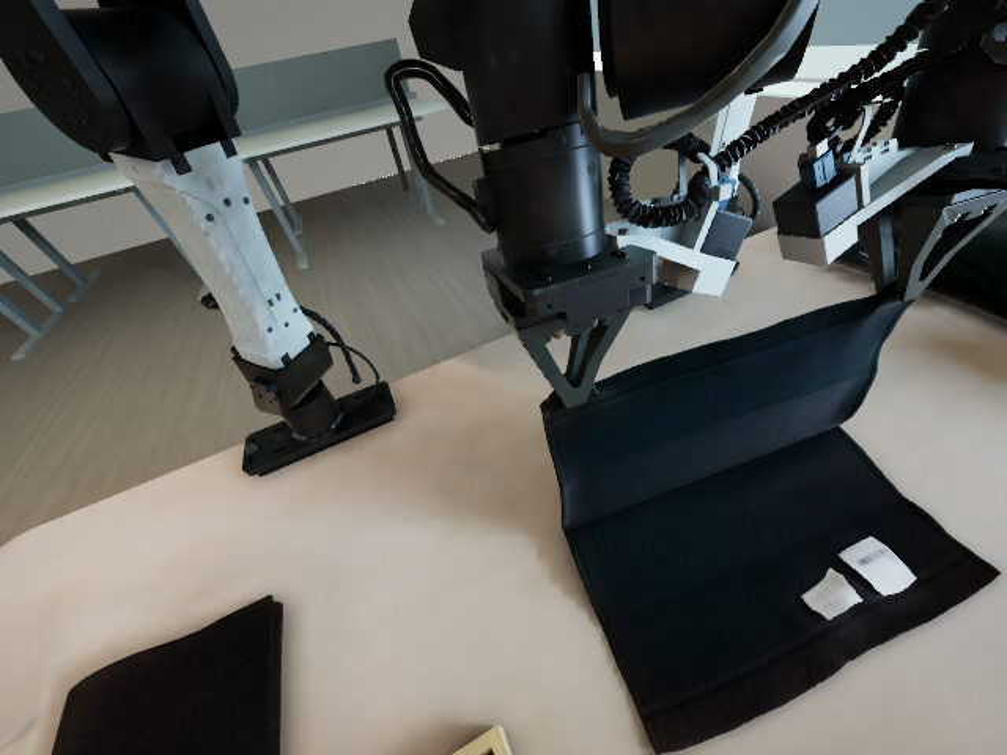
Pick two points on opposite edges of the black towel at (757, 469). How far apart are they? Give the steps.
Actual span: about 25.5 cm
Edges: (717, 341), (825, 679)
Span in pixels = sqrt((825 - 717)^2 + (679 - 341)^2) = 355 px
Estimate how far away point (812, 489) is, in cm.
35.2
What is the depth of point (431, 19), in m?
0.152
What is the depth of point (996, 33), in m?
0.184
